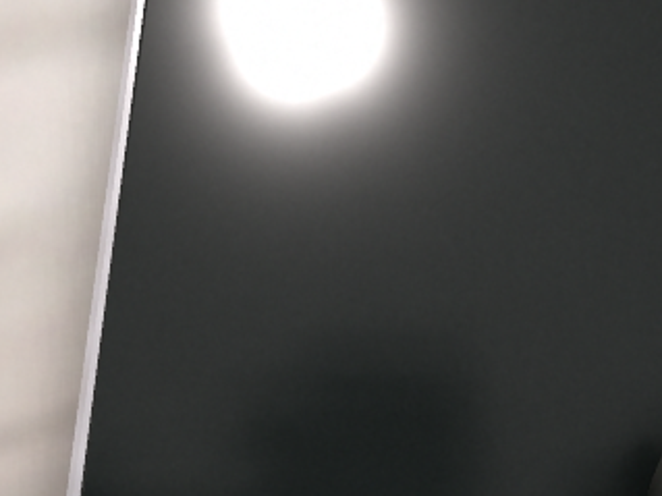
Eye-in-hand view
Question: What distance is there between the surface at 21,470 and the surface at 212,318?
Answer: 3.5cm

Question: Any idea how far the surface at 81,480 is from the surface at 86,38?
Answer: 6.0cm

Question: In this picture, how far from the camera is the surface at 86,38?
Answer: 17.6cm

Question: please estimate depth for the surface at 212,318
Answer: 15.5cm

Question: Estimate the distance between the camera and the surface at 81,480.
Answer: 15.3cm

Question: How far is the surface at 565,266 from me, looking through this camera?
Answer: 15.5cm

